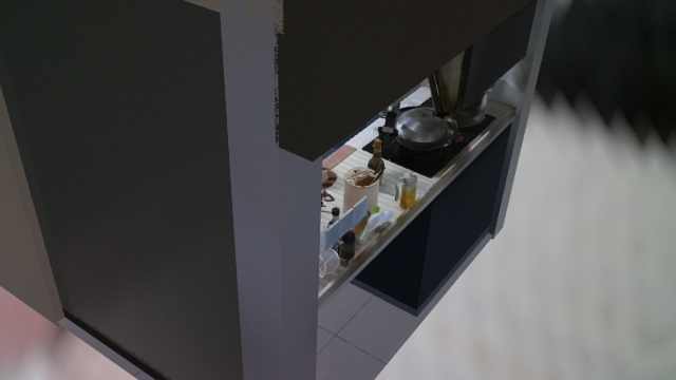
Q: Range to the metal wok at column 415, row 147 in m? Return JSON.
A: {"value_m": 3.38}
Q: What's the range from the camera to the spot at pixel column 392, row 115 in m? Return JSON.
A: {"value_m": 3.01}
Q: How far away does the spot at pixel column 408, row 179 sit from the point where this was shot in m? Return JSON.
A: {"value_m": 3.07}
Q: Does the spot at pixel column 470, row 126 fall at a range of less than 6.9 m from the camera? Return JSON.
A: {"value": true}
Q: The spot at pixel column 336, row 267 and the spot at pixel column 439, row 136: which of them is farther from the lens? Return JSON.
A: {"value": "spot at pixel column 439, row 136"}
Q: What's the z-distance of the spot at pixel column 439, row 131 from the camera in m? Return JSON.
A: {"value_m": 3.40}
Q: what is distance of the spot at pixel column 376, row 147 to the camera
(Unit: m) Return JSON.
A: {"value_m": 3.19}
